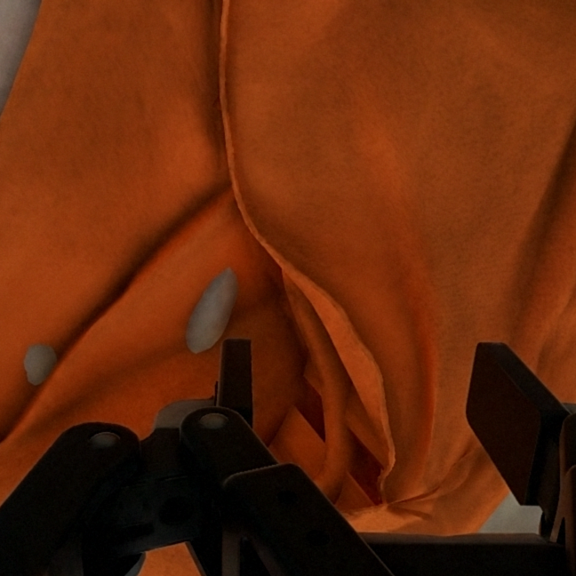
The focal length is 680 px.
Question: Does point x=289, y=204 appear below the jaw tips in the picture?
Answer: no

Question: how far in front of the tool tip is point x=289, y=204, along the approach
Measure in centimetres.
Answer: 8.4 cm

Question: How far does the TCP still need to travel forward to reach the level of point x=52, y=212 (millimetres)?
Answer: 83 mm

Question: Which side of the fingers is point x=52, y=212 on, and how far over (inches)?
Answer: left 3.7 in

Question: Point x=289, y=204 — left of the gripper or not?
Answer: yes

